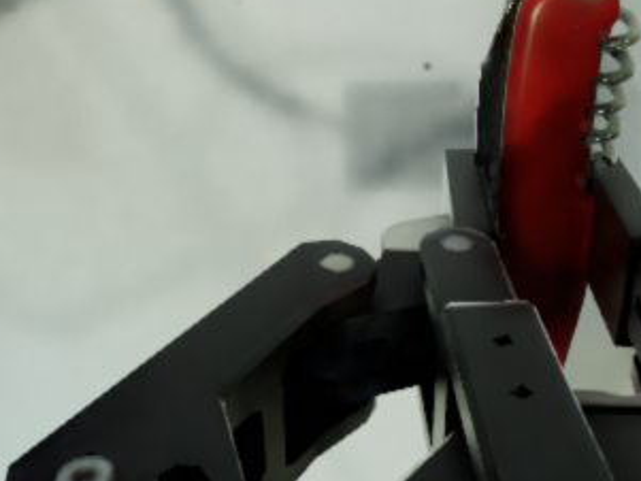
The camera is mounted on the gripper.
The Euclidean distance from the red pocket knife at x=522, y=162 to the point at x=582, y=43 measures 2.4 cm.
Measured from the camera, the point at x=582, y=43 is 13.5 cm away.
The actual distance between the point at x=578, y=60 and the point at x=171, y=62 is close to 9.9 cm.
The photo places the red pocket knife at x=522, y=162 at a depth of 14.7 cm.
